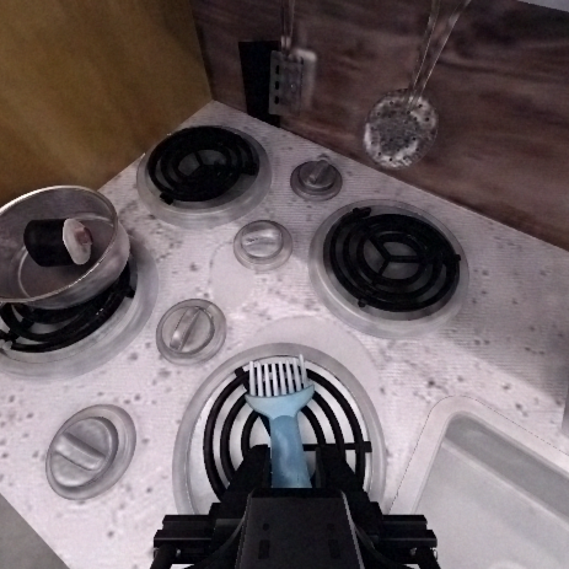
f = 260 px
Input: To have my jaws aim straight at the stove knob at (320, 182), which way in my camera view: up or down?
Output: Up
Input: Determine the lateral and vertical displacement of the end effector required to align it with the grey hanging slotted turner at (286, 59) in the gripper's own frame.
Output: Left 0.4 cm / up 26.5 cm
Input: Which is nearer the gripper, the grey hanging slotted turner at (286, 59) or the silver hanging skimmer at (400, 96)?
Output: The silver hanging skimmer
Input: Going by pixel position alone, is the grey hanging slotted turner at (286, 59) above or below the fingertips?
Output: Above
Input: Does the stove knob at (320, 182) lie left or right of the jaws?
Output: Right
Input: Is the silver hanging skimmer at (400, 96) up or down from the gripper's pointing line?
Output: Up
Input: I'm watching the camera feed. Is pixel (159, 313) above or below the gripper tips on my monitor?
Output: Above
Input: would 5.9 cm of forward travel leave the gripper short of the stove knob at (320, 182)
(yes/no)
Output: Yes
